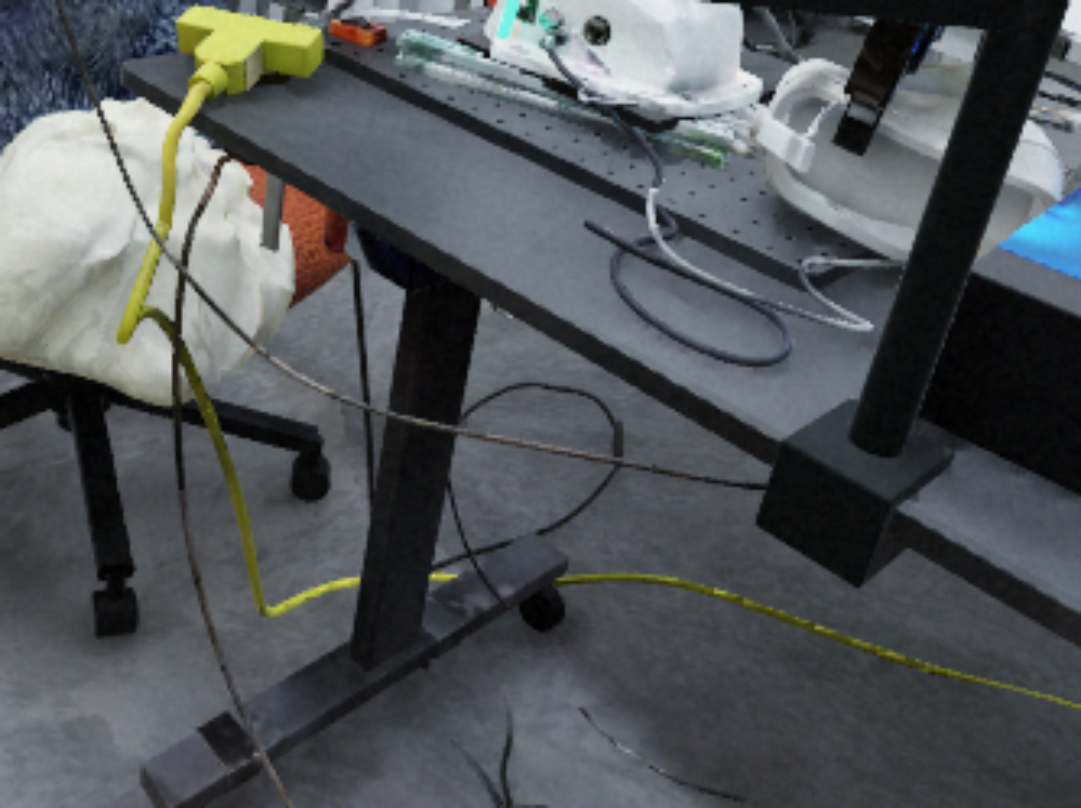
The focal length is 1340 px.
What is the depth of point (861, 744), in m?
1.556
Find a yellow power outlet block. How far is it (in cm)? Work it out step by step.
Position in the image: (284, 50)
Edge pixels: (195, 56), (307, 28)
Span in the image = √((307 - 195)² + (56 - 28)²) = 115 px
True span ≈ 8.9 cm
Distance from the camera = focal length · true span / span in the image = 1340 · 8.9 / 115 = 103.7 cm
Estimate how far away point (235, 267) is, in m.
1.319
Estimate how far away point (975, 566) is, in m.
0.607
